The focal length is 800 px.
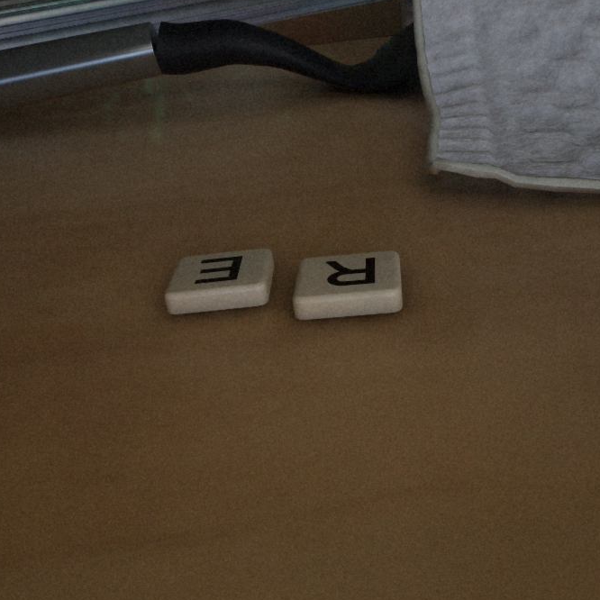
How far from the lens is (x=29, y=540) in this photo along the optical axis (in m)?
0.096

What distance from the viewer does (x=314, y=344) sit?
13.1cm

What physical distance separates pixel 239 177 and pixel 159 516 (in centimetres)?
14.0

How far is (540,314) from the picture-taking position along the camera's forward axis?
130 millimetres

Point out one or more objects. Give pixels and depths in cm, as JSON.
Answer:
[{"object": "white towel", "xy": [583, 6], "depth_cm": 23.8}, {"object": "silver rod", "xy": [83, 68], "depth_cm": 30.5}]

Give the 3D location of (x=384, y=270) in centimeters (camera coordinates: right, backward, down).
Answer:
(1.5, -14.2, -0.5)

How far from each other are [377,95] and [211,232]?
0.441 feet

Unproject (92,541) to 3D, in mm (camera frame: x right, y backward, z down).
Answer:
(-25, -94, 29)

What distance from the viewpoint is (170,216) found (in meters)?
0.201

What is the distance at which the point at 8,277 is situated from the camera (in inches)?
6.97

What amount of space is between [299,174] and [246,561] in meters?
0.146

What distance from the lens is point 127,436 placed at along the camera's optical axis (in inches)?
4.49

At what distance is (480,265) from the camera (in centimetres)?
15.0

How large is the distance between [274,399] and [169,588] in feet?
0.122

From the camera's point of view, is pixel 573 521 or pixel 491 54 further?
pixel 491 54

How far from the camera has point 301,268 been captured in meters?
0.148

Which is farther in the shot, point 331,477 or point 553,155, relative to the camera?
point 553,155

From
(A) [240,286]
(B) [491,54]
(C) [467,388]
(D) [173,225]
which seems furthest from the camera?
(B) [491,54]
